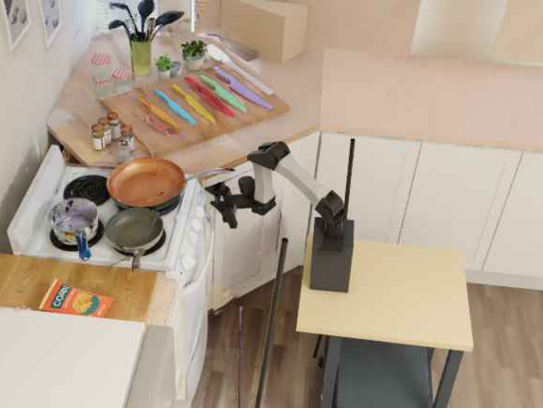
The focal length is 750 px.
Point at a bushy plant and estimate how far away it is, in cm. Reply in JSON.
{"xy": [191, 55], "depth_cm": 354.5}
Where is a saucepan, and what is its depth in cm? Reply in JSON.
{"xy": [75, 227], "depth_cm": 269.4}
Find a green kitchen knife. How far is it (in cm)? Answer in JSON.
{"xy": [234, 102], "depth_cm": 330.8}
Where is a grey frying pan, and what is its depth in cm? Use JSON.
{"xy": [127, 232], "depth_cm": 267.3}
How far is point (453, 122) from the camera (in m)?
3.34
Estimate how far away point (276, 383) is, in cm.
331.0
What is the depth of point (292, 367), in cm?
338.0
